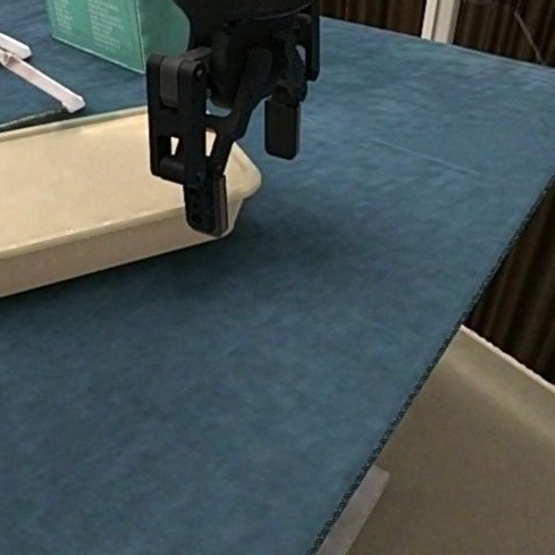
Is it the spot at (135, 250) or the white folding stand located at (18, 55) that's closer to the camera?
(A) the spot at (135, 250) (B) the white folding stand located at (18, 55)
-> (A)
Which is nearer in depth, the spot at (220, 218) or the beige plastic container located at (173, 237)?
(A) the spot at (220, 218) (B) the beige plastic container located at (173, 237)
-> (A)
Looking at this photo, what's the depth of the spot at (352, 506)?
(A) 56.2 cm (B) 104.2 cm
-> (B)
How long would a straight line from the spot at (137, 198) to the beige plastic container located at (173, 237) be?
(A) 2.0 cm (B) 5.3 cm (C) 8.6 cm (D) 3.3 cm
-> (D)
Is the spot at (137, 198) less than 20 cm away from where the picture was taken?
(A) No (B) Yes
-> (A)
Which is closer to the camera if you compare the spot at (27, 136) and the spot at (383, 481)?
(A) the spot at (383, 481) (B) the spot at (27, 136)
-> (B)
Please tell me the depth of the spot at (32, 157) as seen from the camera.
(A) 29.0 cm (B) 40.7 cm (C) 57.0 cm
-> (B)
